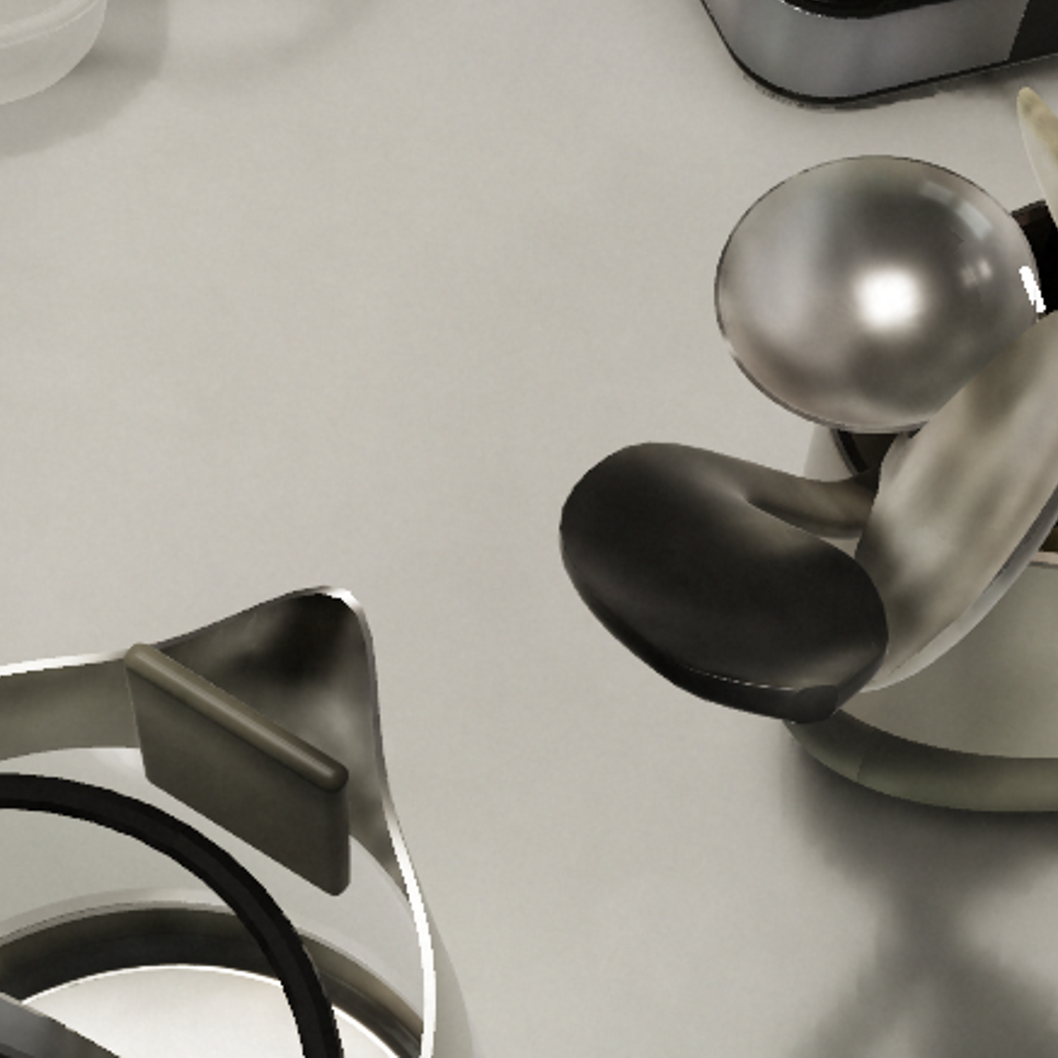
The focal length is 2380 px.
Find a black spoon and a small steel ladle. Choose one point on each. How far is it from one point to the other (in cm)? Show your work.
Black spoon: pixel (657, 575), depth ≈ 34.7 cm
Small steel ladle: pixel (897, 257), depth ≈ 48.8 cm
Gap across the image ≈ 7.4 cm
Depth gap = 48.8 - 34.7 = 14.1 cm
Total distance = √(gap across the image² + depth gap²) = √(7.4² + 14.1²) = 15.9 cm
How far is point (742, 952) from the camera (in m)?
0.598
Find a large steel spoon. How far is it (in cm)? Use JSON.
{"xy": [972, 524], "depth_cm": 40.6}
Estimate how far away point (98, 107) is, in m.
0.708
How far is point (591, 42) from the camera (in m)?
0.746
